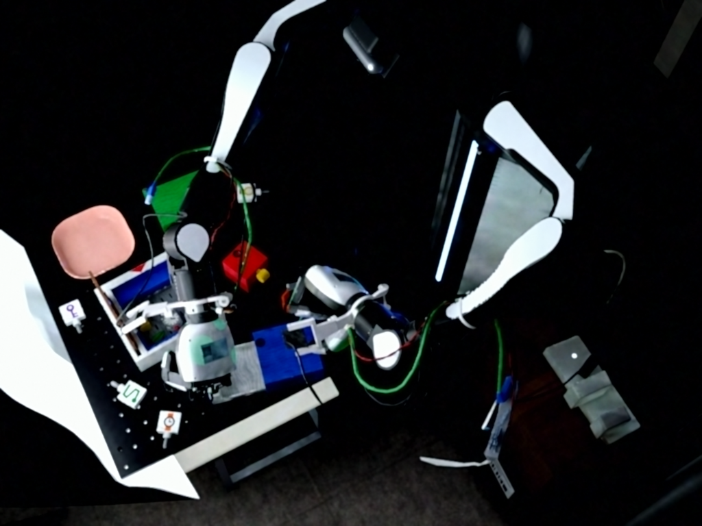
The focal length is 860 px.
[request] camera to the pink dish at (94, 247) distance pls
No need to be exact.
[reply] roughly 5 feet
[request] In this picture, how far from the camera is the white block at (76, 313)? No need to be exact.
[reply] roughly 5 feet
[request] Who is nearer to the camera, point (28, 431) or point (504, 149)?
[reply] point (504, 149)
